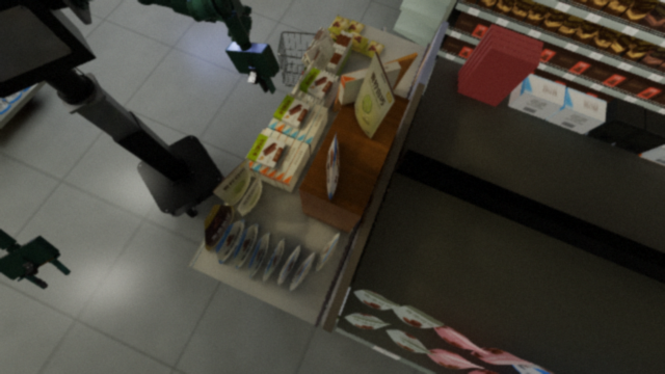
Along the viewing direction, how far away is the pale green snack bag at pixel <381, 100>? (Unit: cm)
62.9 cm.
The biscuit box at pixel <304, 153> or the spot at pixel <230, 345>: which one is nearer the camera?
The biscuit box at pixel <304, 153>.
Give me the range from the camera to the snack pouch at pixel <244, 239>. (Unit: cm)
82.1 cm.
Which is at less depth: the spot at pixel <201, 131> or the spot at pixel <205, 318>?
The spot at pixel <205, 318>.
Tell me: the spot at pixel <603, 294> or the spot at pixel <628, 187>, which is nearer the camera?
The spot at pixel <603, 294>.
I'm trying to figure out if the spot at pixel <396, 102> or the spot at pixel <460, 194> is closer to the camera. Which?
The spot at pixel <396, 102>.
